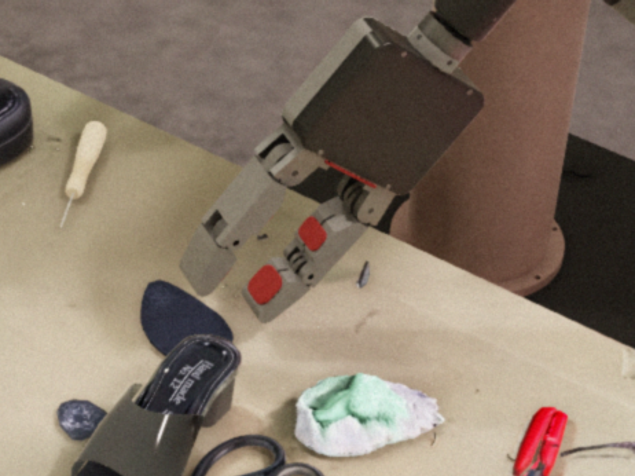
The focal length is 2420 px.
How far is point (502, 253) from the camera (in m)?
2.56
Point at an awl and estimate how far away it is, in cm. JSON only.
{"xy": [92, 139], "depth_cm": 228.3}
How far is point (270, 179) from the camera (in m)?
1.97
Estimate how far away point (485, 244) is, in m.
2.55
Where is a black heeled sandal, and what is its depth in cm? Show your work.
Position in the image: (201, 395)
Opposite edges: (106, 415), (186, 466)
Apparent size = sqrt((186 - 106)**2 + (466 - 415)**2) = 95 px
Real size ~ 7.5 cm
Distance from the camera = focal length * real size / apparent size = 2420 * 7.5 / 95 = 191.1 cm
